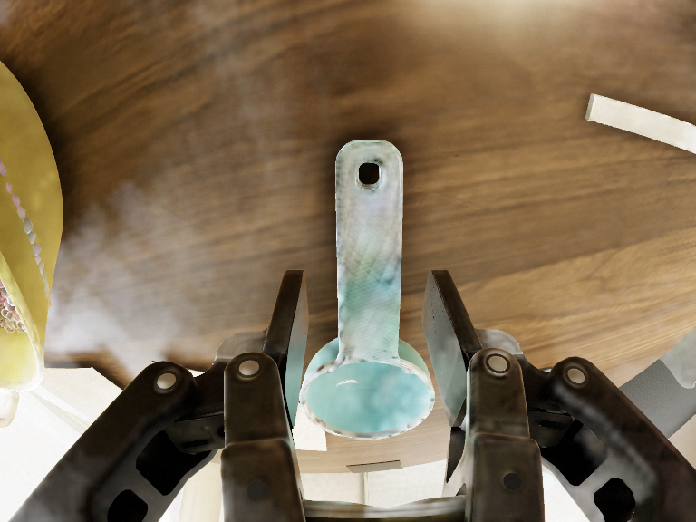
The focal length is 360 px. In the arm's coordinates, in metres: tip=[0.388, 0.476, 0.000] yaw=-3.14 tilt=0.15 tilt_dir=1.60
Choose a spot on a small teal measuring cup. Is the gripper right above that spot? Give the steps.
Small teal measuring cup: pixel (377, 391)
Where the gripper would land: (365, 271)
Error right in the image ≈ 0.010 m
Error up in the image ≈ -0.092 m
Image right, in the arm's axes = (cos(yaw), sin(yaw)) = (cos(-3.14), sin(-3.14)) = (-1.000, -0.002)
Image up, in the arm's axes = (-sin(yaw), cos(yaw)) = (0.002, -1.000)
Move = error right × image right + error up × image up = 0.010 × (-1.000, -0.002) + (-0.092) × (0.002, -1.000) = (-0.010, 0.092) m
Target = tip + move = (0.388, 0.476) + (-0.010, 0.092) = (0.378, 0.568) m
Length of the move = √((-0.010)² + 0.092²) = 0.093 m
Lined up (within 0.02 m)? 0.093 ≥ 0.02, so no
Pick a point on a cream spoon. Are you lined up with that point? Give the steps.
Cream spoon: pixel (661, 124)
Where the gripper would land: (365, 271)
Error right in the image ≈ 0.116 m
Error up in the image ≈ 0.063 m
Image right, in the arm's axes = (cos(yaw), sin(yaw)) = (cos(-3.14), sin(-3.14)) = (-1.000, -0.002)
Image up, in the arm's axes = (-sin(yaw), cos(yaw)) = (0.002, -1.000)
Move = error right × image right + error up × image up = 0.116 × (-1.000, -0.002) + 0.063 × (0.002, -1.000) = (-0.116, -0.063) m
Target = tip + move = (0.388, 0.476) + (-0.116, -0.063) = (0.272, 0.413) m
Length of the move = √((-0.116)² + (-0.063)²) = 0.132 m
Lined up (within 0.02 m)? 0.132 ≥ 0.02, so no
